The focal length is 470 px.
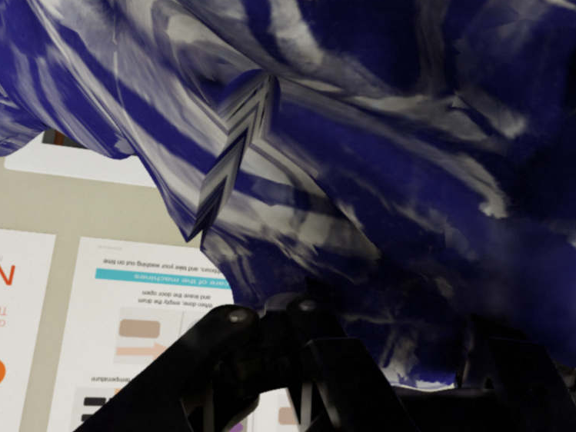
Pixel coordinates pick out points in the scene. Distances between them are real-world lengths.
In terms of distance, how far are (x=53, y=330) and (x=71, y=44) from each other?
558 millimetres

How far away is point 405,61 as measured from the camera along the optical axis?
10.5 cm

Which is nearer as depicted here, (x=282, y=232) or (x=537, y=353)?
(x=537, y=353)

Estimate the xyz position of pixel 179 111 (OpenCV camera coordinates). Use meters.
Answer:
(-0.023, -0.022, 0.102)

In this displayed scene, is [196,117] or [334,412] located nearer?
[334,412]

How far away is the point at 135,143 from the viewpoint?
126 mm

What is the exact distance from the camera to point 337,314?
0.14m

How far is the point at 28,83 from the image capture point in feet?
0.47

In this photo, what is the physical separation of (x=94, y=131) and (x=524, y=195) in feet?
0.41

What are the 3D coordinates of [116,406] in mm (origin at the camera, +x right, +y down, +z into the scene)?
(-31, 35, 83)

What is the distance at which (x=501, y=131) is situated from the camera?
106 mm

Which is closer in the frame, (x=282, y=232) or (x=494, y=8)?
(x=494, y=8)

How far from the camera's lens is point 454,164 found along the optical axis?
0.10 meters

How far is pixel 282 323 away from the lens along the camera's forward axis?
123 mm

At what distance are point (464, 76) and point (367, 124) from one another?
27mm

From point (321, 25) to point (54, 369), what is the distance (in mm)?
591

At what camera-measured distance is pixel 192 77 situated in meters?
0.08

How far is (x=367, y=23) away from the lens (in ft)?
0.33

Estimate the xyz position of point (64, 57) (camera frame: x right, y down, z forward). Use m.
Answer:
(-0.056, -0.039, 0.120)

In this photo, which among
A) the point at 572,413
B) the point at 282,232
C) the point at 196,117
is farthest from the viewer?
the point at 282,232

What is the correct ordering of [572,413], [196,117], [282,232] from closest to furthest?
1. [572,413]
2. [196,117]
3. [282,232]

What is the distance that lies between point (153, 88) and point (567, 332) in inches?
4.20

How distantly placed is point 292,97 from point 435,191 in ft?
0.11
